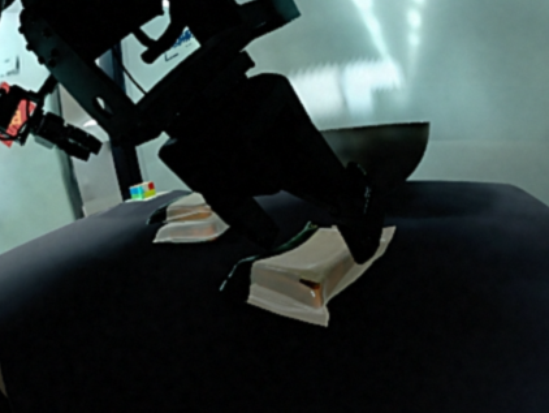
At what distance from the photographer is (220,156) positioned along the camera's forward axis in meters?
0.13

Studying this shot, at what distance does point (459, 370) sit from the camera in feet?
0.35

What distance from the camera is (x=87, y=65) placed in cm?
7.1

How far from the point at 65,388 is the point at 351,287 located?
257 mm

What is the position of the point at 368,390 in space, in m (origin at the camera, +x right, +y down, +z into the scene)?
(0.054, 0.102, 0.116)

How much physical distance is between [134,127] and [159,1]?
2.96 inches

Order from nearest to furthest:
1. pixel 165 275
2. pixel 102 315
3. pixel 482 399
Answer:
pixel 482 399, pixel 102 315, pixel 165 275

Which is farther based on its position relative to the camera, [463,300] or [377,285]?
[377,285]

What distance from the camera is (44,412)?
91 mm

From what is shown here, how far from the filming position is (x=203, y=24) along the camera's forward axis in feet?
0.45

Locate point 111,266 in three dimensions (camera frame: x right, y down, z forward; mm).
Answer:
(-254, 92, 347)

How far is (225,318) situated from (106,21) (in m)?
0.22

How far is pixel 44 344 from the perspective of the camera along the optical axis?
164mm

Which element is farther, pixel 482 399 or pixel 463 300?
pixel 463 300

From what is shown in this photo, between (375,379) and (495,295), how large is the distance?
131 millimetres

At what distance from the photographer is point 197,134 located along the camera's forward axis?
0.403 feet

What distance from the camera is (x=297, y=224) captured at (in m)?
0.41
